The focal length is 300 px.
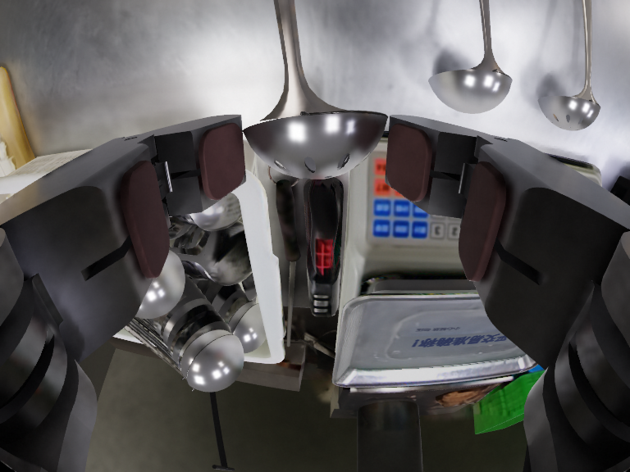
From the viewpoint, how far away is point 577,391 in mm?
28

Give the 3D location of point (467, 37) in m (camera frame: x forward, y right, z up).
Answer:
(0.208, 0.137, 0.179)

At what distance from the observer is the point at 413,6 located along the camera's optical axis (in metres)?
0.20

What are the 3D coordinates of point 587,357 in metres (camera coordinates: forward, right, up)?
(0.028, 0.038, -0.017)

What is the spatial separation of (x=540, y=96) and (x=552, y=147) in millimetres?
72

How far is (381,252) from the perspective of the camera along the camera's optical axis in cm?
26.6

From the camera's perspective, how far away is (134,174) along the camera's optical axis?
0.06m

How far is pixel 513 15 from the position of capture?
0.18 m

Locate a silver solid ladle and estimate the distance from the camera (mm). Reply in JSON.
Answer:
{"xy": [478, 94], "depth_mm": 187}

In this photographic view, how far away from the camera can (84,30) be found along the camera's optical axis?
0.20 meters

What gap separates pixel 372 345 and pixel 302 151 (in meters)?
0.28

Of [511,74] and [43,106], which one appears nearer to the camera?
[511,74]

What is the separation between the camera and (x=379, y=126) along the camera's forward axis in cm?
11.9

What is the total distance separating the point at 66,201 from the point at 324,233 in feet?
0.90

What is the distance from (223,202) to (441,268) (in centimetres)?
21.1

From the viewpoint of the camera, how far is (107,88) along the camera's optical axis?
0.819 feet

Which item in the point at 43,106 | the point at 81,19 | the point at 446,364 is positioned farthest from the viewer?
the point at 446,364

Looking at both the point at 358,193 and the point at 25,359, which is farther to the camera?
the point at 358,193

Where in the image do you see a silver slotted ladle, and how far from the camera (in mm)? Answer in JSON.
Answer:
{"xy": [307, 142], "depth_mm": 110}
